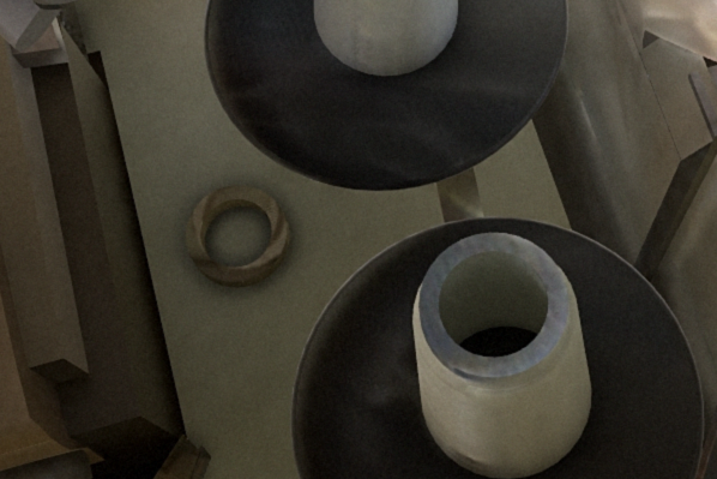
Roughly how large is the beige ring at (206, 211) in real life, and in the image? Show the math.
True size ≈ 5.6 cm
Edge pixels: (195, 264), (280, 207)
Size in the image = √((280 - 195)² + (264 - 207)²) = 102 px
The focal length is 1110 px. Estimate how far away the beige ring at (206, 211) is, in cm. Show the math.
Depth = focal length · true size / size in the image = 1110 · 5.6 / 102 = 60.9 cm
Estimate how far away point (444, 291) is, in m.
0.255
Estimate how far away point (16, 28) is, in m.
0.243
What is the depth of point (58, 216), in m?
0.559
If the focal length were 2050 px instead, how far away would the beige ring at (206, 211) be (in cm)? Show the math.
Depth = focal length · true size / size in the image = 2050 · 5.6 / 102 = 112.5 cm
